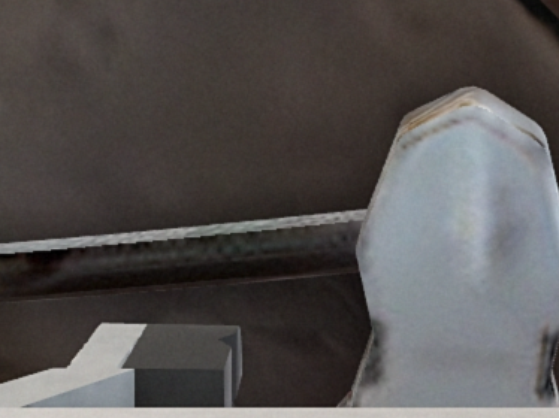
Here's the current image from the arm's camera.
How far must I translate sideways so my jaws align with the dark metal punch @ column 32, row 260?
I'd say 55 mm left.
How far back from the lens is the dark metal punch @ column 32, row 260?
That's 143 mm.
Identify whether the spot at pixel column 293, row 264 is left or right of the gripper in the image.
Hmm, left.
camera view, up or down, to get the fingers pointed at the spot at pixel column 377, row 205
Up, in the image.
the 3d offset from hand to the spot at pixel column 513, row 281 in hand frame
The move is 7 mm right, 9 mm up and 11 mm forward.
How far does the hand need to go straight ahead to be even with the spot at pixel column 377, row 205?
The spot at pixel column 377, row 205: 10 mm.
